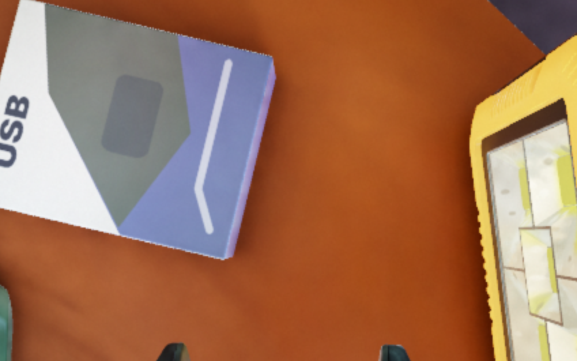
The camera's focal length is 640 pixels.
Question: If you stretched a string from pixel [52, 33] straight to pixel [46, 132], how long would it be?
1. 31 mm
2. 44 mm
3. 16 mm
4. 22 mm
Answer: 2.

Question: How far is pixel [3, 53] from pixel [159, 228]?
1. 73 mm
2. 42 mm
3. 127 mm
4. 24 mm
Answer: 3.

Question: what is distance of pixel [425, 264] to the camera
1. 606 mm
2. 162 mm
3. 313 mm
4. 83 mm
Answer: 3.

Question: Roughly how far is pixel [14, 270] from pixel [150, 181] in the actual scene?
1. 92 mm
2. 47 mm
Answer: 1.

